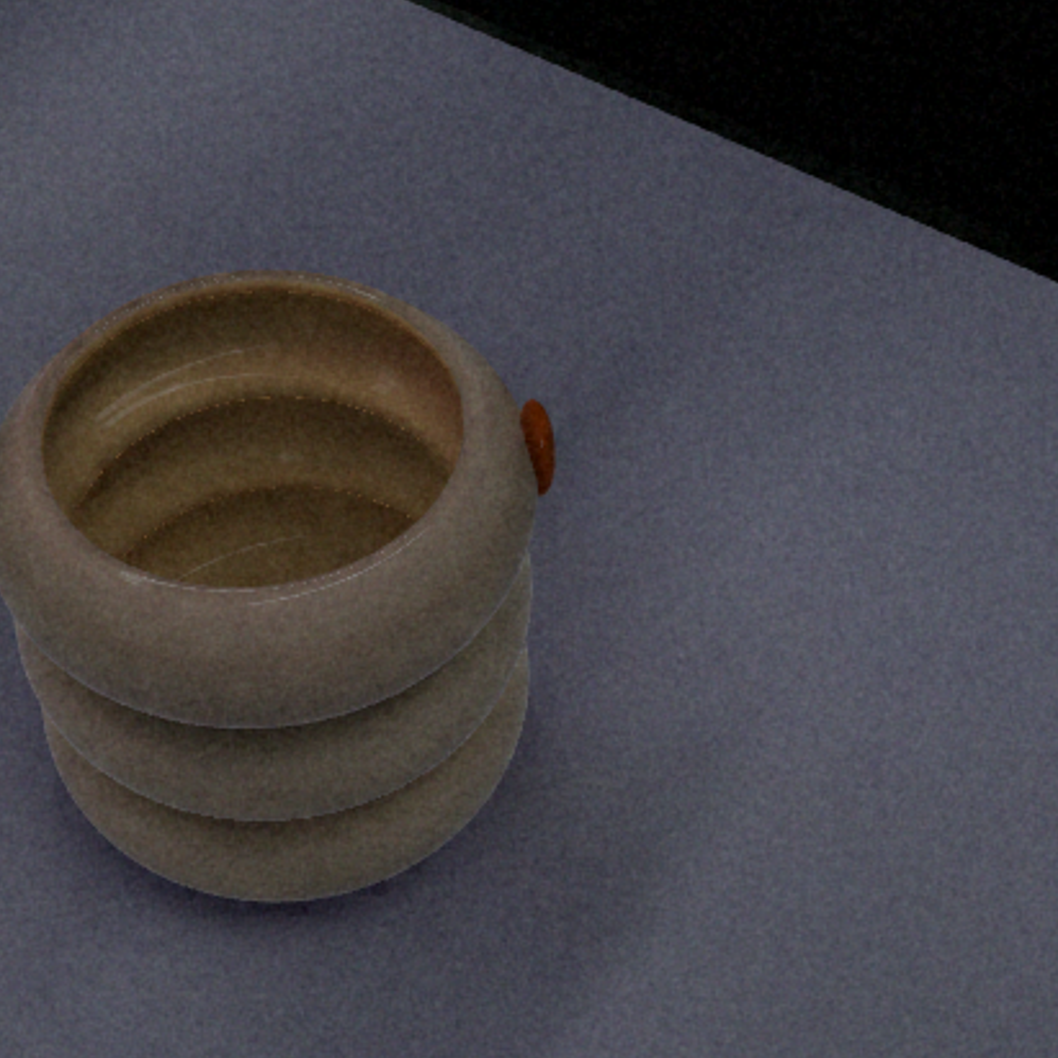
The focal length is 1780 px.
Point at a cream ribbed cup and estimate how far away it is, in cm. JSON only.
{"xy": [312, 644], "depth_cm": 30.8}
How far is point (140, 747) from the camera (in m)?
0.333
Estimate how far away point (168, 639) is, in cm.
30.7
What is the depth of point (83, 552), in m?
0.311
